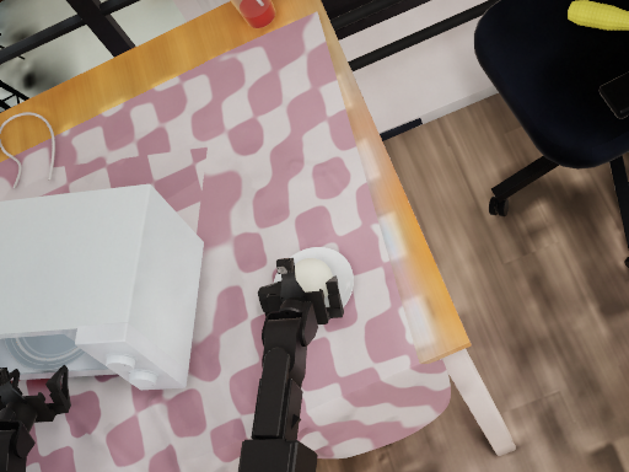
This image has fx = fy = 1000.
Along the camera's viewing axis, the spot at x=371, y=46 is 302 centimetres out.
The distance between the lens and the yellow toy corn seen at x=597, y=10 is 217 centimetres.
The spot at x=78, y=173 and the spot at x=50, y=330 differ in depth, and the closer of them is the spot at x=50, y=330.
